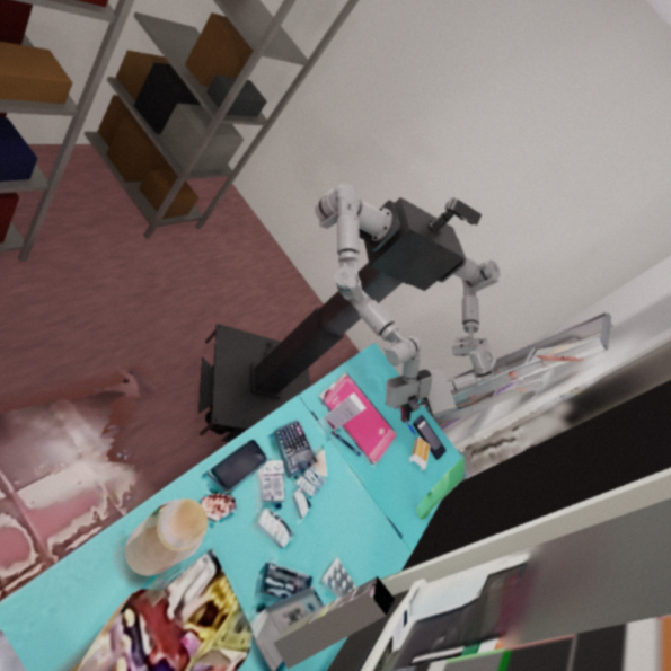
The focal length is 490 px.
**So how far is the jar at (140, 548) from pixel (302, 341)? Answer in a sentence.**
Between the jar at (140, 548) and pixel (302, 341), the distance is 132 cm.

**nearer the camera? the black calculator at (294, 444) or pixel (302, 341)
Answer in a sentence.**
Of pixel (302, 341) and the black calculator at (294, 444), the one nearer the lens is the black calculator at (294, 444).

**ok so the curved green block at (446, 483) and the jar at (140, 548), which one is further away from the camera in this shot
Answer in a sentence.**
Of the curved green block at (446, 483) and the jar at (140, 548), the camera is farther from the curved green block.

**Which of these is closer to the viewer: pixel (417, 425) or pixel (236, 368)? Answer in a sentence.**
Between pixel (236, 368) and pixel (417, 425), the nearer to the camera turns out to be pixel (417, 425).

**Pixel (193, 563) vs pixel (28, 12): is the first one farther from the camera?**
no

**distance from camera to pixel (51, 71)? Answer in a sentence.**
In camera coordinates, pixel (51, 71) has a depth of 178 cm.

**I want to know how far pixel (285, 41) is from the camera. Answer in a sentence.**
Measured from the camera, pixel (285, 41) is 244 cm away.

